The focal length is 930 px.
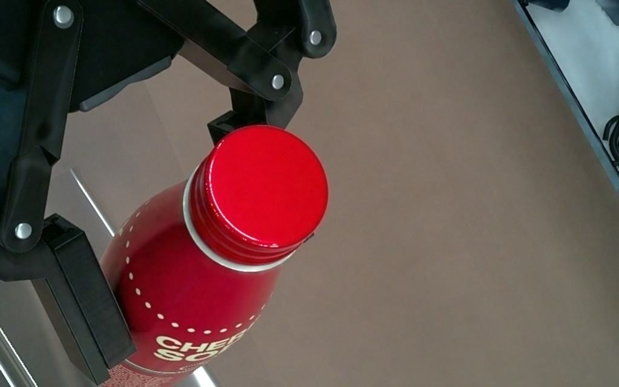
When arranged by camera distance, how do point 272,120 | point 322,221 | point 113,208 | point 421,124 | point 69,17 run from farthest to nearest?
point 421,124 → point 322,221 → point 113,208 → point 272,120 → point 69,17

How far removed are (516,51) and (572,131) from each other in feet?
0.219

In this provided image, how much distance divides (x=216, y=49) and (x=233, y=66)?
1.0cm

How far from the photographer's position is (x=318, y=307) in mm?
537

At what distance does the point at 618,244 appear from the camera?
23.66 inches

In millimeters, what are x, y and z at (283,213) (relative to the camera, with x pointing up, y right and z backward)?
(-5, -6, -223)

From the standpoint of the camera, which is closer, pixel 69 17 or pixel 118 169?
pixel 69 17

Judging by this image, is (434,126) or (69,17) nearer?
(69,17)

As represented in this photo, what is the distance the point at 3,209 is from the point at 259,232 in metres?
0.071

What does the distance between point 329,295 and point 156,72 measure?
0.978 feet

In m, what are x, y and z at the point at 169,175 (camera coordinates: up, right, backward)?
(0.011, -0.081, -0.541)

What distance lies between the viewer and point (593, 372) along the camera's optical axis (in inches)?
22.49

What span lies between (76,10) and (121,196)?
300 mm

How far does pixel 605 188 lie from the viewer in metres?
0.611

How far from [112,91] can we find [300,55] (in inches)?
2.59

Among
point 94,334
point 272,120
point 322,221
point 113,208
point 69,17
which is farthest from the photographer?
point 322,221

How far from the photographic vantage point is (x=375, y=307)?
0.547 meters

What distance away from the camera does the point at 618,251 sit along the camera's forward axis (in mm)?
600

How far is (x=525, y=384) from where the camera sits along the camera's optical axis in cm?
55.6

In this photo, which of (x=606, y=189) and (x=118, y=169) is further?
(x=606, y=189)

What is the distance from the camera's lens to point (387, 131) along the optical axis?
0.594 m

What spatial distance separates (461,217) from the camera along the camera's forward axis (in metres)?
0.586

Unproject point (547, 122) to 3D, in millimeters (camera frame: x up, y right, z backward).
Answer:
(47, 159, -622)
